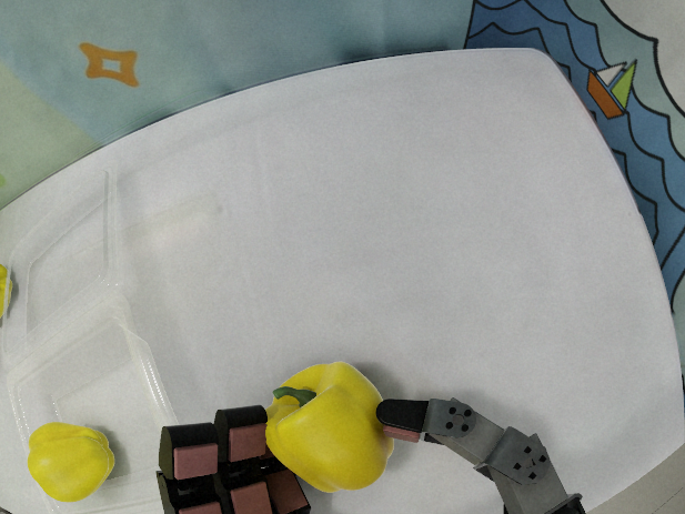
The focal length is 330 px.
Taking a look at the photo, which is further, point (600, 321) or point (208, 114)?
point (208, 114)

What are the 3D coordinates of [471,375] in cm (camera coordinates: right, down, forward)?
(9.6, 8.9, 22.2)

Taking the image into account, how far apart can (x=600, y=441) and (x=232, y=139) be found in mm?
447

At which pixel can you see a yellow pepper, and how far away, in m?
(54, 467), 0.159 m

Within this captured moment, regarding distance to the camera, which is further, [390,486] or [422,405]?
[390,486]

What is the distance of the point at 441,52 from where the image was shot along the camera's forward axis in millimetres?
315

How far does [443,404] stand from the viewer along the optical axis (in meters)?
0.155

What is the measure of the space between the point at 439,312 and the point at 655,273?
0.239m

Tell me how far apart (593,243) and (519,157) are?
107 mm

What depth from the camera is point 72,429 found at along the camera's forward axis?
0.198 m

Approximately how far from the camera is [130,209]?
0.973 feet

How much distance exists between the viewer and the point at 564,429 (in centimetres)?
19.9

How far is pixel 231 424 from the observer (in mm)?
148

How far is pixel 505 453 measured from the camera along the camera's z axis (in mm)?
128

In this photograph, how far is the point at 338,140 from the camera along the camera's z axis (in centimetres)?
29.0

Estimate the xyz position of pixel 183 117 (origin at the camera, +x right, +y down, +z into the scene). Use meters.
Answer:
(-0.183, -0.160, 0.324)

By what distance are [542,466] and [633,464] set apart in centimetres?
20.0

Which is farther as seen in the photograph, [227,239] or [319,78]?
[319,78]
